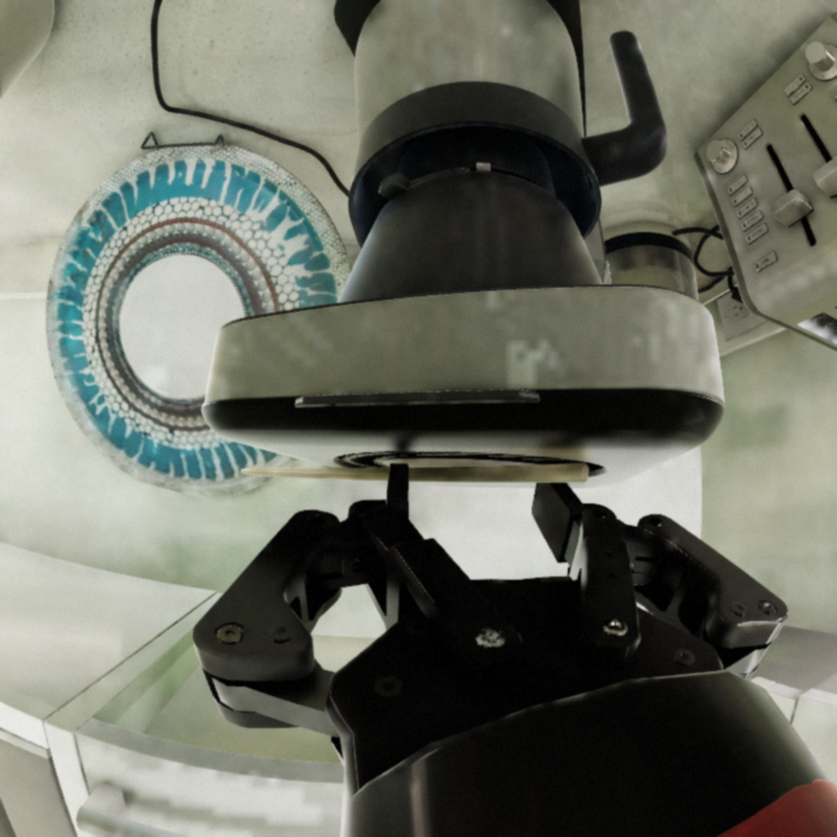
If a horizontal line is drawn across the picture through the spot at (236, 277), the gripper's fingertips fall below it.
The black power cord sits 39.7 centimeters from the gripper's fingertips.
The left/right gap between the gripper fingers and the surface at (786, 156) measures 27.9 centimeters to the right.
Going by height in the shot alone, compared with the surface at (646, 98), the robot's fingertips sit lower.
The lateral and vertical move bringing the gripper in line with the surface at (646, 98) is 9.3 centimeters to the right and 18.4 centimeters up.
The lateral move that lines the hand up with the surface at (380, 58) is 4.0 centimeters to the left.
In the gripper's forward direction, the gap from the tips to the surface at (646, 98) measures 3.2 centimeters.
